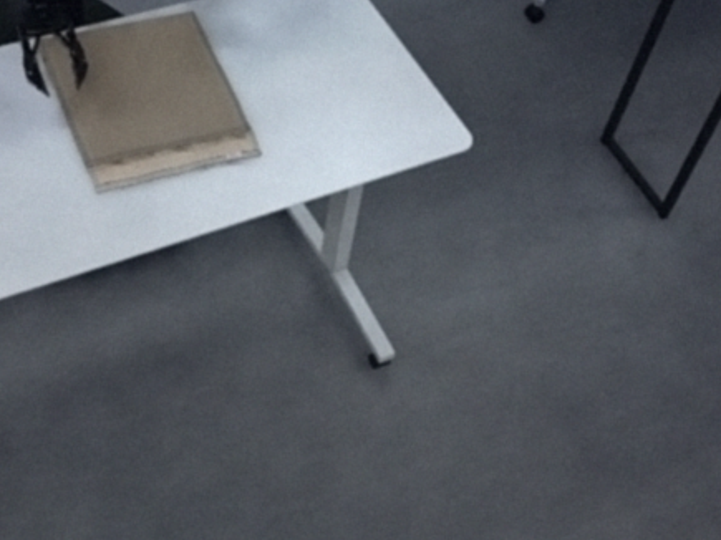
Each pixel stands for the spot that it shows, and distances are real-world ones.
dist the point at (670, 295) to the point at (450, 43): 3.6 ft
the brown folded sheet at (145, 91) depth: 7.7 ft
the point at (226, 530) or the point at (715, 282) farther away: the point at (715, 282)
lens-to-point at (216, 525) distance: 8.7 ft
range to the point at (164, 421): 9.2 ft
depth order the point at (450, 43) vs the point at (670, 295) - farther: the point at (450, 43)
the point at (32, 250) depth (from camera): 6.8 ft
